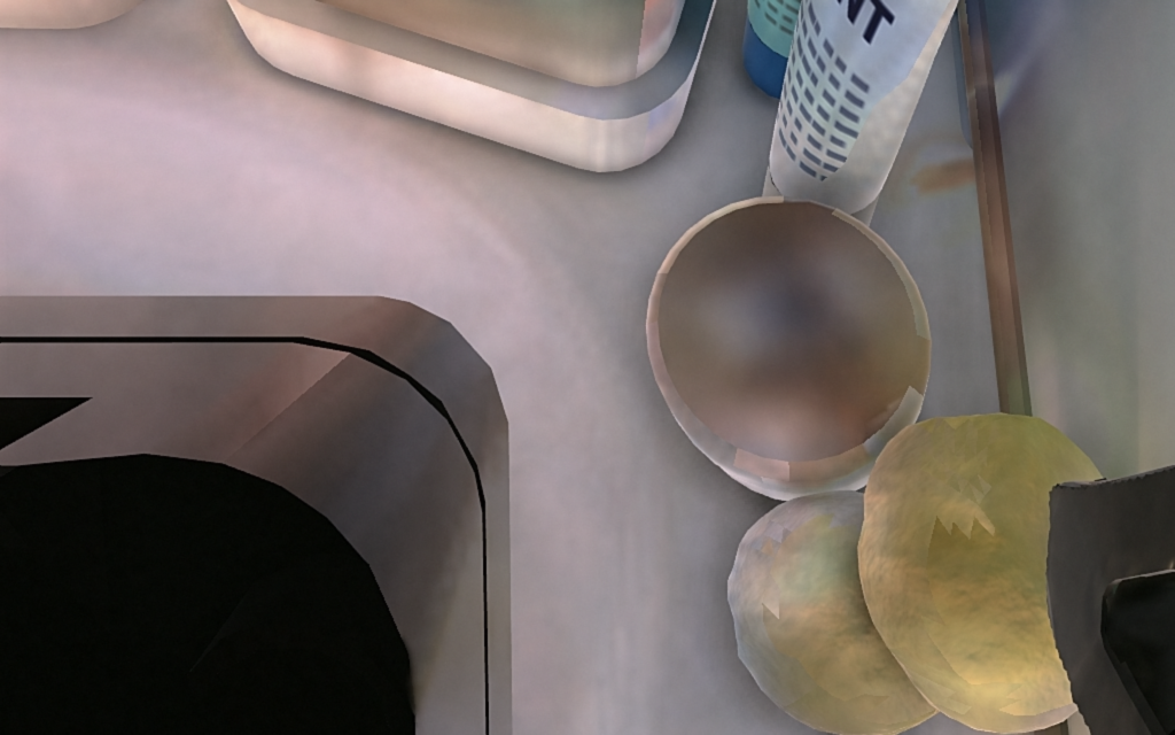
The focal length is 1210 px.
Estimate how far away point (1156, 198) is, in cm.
21.3
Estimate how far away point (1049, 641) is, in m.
0.20
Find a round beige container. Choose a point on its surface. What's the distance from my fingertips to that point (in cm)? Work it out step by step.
Where the fingertips would meet: at (559, 556), depth ≈ 11.4 cm
Round beige container: at (778, 379), depth ≈ 25.2 cm
Forward = object depth - fingertip depth = 25.2 - 11.4 = 13.8 cm
Right of the fingertips ≈ 4.3 cm
Down from the fingertips ≈ -1.5 cm
Straight-line distance = √(forward² + right² + down²) = √(13.8² + 4.3² + (-1.5)²) = 14.5 cm
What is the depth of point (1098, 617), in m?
0.10
